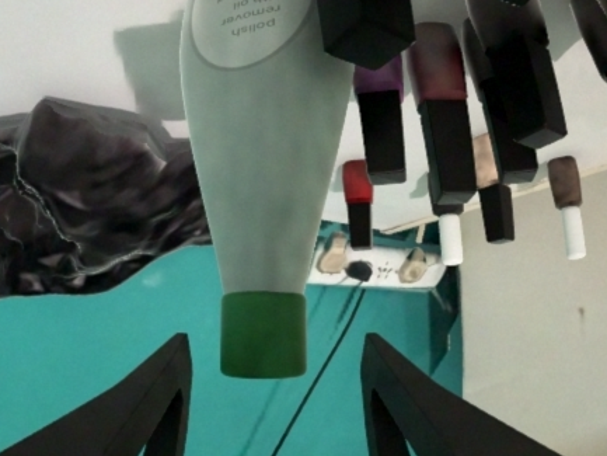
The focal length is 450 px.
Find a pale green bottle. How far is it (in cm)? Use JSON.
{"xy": [247, 80], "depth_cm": 11.9}
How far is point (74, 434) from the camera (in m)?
0.060
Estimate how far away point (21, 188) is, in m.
0.267
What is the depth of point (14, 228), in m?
0.282
